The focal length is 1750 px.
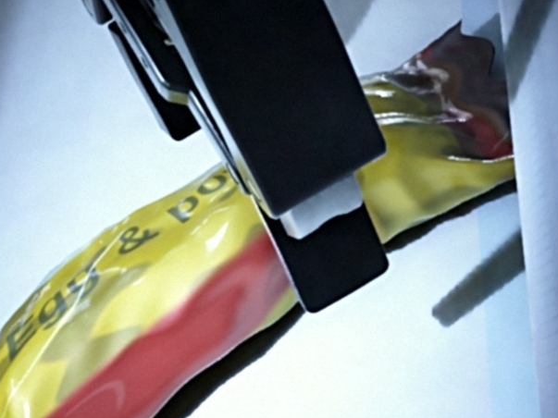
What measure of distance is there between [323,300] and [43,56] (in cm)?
22.5

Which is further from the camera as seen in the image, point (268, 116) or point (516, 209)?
point (516, 209)

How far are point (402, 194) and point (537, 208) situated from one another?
4.28 inches

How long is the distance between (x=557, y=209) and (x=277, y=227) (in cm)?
8.5

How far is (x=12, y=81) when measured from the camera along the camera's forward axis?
0.583 meters

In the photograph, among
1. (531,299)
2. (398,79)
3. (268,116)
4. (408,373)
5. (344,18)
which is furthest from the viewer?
(344,18)

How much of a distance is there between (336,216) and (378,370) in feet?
0.160

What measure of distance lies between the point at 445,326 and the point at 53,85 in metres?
0.204

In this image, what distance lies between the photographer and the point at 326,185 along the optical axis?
345mm

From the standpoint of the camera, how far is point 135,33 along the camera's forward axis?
1.195ft

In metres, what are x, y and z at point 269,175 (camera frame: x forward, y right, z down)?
(0.339, -0.002, -0.007)

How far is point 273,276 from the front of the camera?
426mm

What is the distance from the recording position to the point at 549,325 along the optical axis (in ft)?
0.976

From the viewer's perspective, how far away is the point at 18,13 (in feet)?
2.015

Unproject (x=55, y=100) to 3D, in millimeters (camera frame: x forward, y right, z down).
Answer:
(563, -72, -35)

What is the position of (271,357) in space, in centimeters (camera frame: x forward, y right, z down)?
(43.4, -0.2, 3.7)

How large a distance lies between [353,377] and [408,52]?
117mm

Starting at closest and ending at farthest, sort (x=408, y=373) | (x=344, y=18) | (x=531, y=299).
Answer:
(x=531, y=299), (x=408, y=373), (x=344, y=18)

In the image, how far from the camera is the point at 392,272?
435 millimetres

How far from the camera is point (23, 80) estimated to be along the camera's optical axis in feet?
1.905

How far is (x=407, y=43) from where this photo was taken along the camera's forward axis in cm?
49.8

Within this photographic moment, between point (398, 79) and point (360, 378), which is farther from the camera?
point (398, 79)
